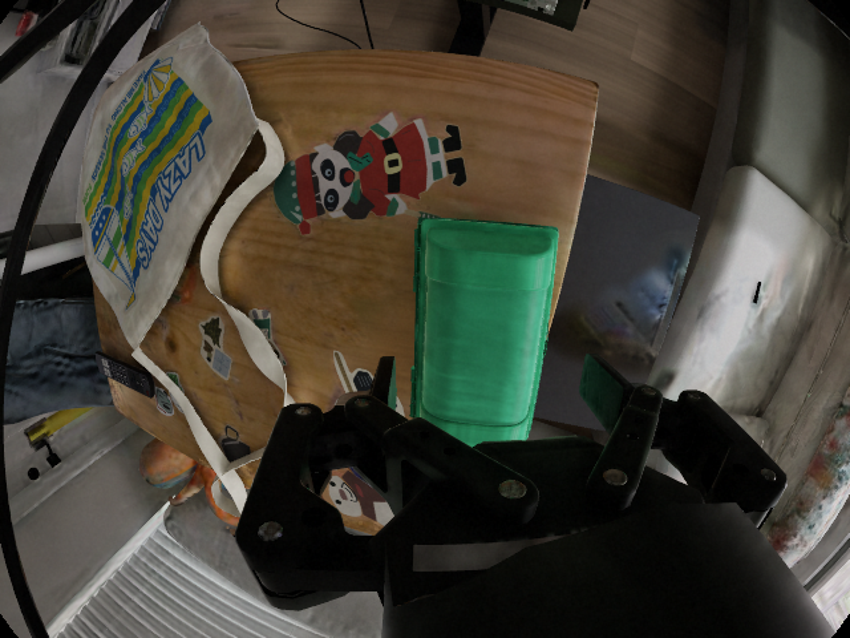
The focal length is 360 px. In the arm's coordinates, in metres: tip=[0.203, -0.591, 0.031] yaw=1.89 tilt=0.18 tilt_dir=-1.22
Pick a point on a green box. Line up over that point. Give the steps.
Green box: at (470, 317)
Spot straight below the gripper: (489, 356)
Gap right in the picture ≈ -0.010 m
Gap up in the picture ≈ 0.020 m
Picture right, in the arm's axes = (cos(yaw), sin(yaw)) = (cos(1.89), sin(1.89)) = (-0.314, 0.949)
Picture up, in the arm's axes = (-sin(yaw), cos(yaw)) = (-0.949, -0.314)
Move = gap right × picture right + gap up × picture up = -0.010 × (-0.314, 0.949) + 0.020 × (-0.949, -0.314) = (-0.016, -0.016) m
Goal = tip + move = (0.203, -0.591) + (-0.016, -0.016) = (0.187, -0.607) m
Length of the move = √((-0.016)² + (-0.016)²) = 0.023 m
Lined up to begin with (within 0.02 m)? 0.023 ≥ 0.02, so no
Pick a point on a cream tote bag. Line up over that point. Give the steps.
Cream tote bag: at (169, 95)
Spot straight below the gripper: (489, 356)
Gap right in the picture ≈ -0.328 m
Gap up in the picture ≈ 0.220 m
Picture right, in the arm's axes = (cos(yaw), sin(yaw)) = (cos(1.89), sin(1.89)) = (-0.314, 0.949)
Picture up, in the arm's axes = (-sin(yaw), cos(yaw)) = (-0.949, -0.314)
Move = gap right × picture right + gap up × picture up = -0.328 × (-0.314, 0.949) + 0.220 × (-0.949, -0.314) = (-0.106, -0.380) m
Goal = tip + move = (0.203, -0.591) + (-0.106, -0.380) = (0.097, -0.971) m
Length of the move = √((-0.106)² + (-0.380)²) = 0.395 m
Lined up to begin with (within 0.02 m)? 0.395 ≥ 0.02, so no
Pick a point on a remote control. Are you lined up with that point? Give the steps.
Remote control: at (146, 387)
Spot straight below the gripper: (489, 356)
Gap right in the picture ≈ -0.422 m
Gap up in the picture ≈ -0.125 m
Picture right, in the arm's axes = (cos(yaw), sin(yaw)) = (cos(1.89), sin(1.89)) = (-0.314, 0.949)
Picture up, in the arm's axes = (-sin(yaw), cos(yaw)) = (-0.949, -0.314)
Move = gap right × picture right + gap up × picture up = -0.422 × (-0.314, 0.949) + (-0.125) × (-0.949, -0.314) = (0.251, -0.361) m
Goal = tip + move = (0.203, -0.591) + (0.251, -0.361) = (0.454, -0.952) m
Length of the move = √(0.251² + (-0.361)²) = 0.440 m
Lined up (within 0.02 m)? 0.440 ≥ 0.02, so no
